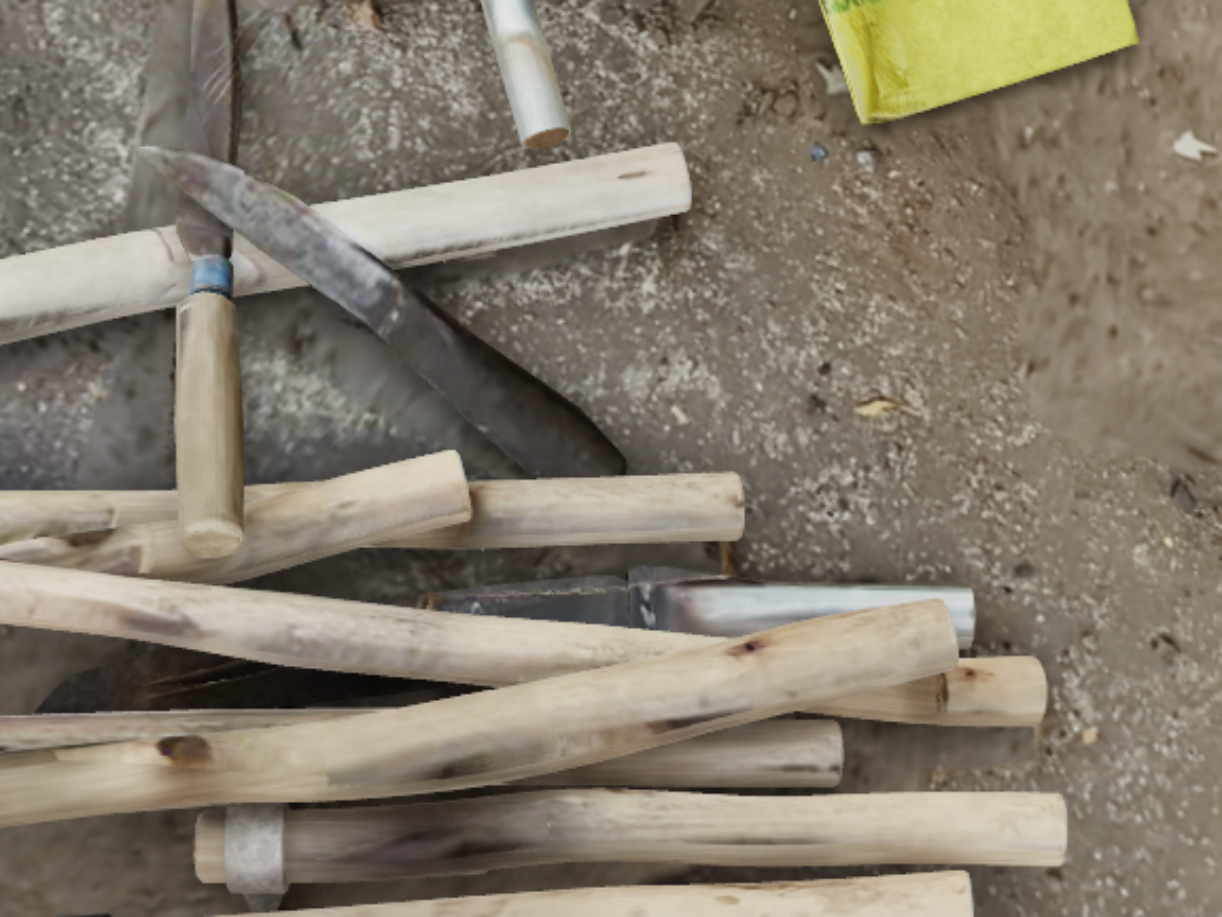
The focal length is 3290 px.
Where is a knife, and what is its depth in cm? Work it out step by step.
Location: (204, 470)
Endpoints: (176, 373), (241, 373)
Span in the image = 241 − 176 = 65 px
Actual span ≈ 3.4 cm
Depth = focal length × actual span / span in the image = 3290 × 3.4 / 65 = 172.1 cm
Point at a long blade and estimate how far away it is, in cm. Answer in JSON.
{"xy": [308, 251], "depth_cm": 177.0}
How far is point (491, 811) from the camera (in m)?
1.667
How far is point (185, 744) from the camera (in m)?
1.640
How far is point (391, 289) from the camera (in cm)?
177.4
